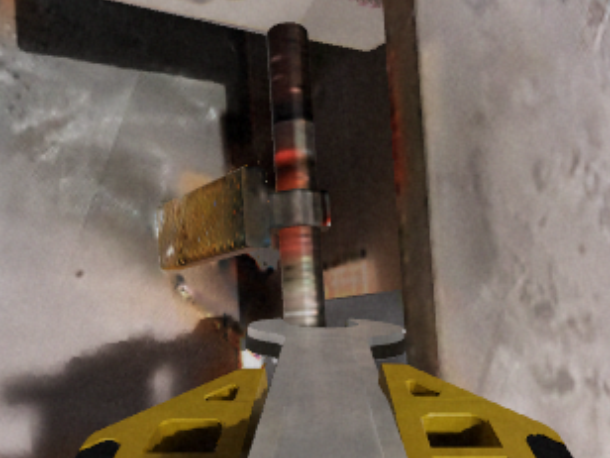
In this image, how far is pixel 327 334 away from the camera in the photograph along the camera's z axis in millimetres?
213

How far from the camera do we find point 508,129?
20.3 centimetres

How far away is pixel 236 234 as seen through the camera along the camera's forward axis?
25.6cm

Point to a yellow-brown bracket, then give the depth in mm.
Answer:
(226, 232), 262 mm

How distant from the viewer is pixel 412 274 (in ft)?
0.606

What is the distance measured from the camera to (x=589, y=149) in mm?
224

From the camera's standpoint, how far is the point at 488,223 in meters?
0.193

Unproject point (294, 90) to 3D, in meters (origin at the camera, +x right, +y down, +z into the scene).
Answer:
(-0.003, -0.049, 0.266)

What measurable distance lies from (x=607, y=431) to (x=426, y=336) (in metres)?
0.077

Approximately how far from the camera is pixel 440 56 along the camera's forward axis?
7.54 inches

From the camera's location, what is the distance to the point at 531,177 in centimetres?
20.6

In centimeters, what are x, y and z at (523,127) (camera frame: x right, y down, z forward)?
(6.3, -2.8, 20.7)
